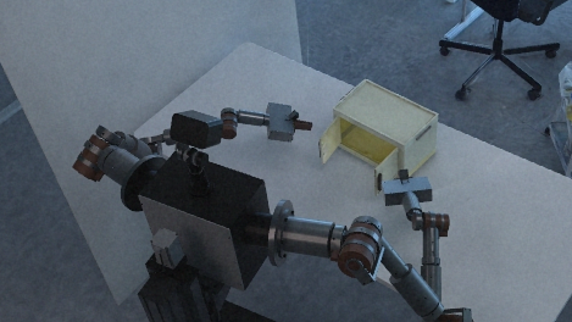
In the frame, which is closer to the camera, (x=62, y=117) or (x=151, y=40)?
(x=62, y=117)

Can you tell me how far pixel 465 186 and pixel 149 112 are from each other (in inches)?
49.59

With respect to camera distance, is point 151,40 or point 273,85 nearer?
point 151,40

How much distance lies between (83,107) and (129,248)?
790 millimetres

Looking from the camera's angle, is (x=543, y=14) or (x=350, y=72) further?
(x=350, y=72)

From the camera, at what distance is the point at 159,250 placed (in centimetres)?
181.9

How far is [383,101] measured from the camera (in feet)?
8.507

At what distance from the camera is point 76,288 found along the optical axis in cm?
338.0

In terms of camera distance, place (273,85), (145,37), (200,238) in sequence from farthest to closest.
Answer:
(273,85) → (145,37) → (200,238)

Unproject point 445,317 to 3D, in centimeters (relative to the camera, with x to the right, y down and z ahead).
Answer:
(42.3, 41.5, 196.6)

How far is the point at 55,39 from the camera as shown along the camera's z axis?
242.5 cm

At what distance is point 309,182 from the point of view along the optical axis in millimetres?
2609

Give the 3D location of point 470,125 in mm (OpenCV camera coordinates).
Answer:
(953, -186, 3862)

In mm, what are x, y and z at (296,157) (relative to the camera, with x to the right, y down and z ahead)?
(40, -11, 2697)

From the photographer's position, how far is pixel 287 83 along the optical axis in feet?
9.812

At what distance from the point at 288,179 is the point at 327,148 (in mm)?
179

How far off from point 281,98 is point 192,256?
106.4cm

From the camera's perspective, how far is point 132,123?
2.891 metres

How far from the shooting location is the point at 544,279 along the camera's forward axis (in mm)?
2244

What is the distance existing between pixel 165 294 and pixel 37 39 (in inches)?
39.80

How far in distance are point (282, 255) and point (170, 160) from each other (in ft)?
1.343

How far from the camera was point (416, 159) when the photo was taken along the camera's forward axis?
100.22 inches

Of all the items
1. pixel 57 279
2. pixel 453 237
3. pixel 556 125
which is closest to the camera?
pixel 453 237
